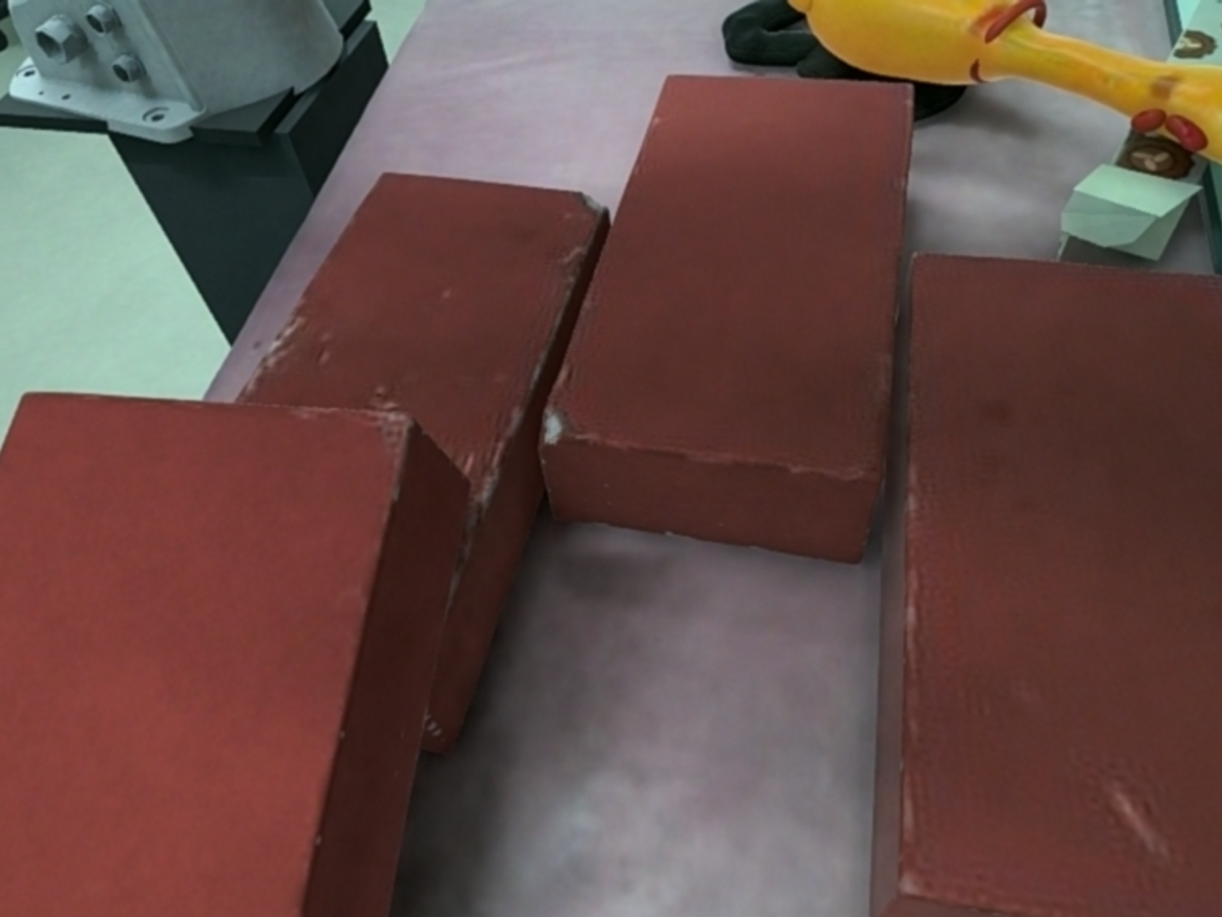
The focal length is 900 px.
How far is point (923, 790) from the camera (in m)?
0.229
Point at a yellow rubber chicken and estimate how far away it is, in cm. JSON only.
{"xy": [1217, 121], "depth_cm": 36.0}
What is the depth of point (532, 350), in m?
0.339
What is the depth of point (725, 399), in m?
0.315
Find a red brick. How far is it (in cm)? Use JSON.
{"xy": [727, 236], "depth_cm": 36.8}
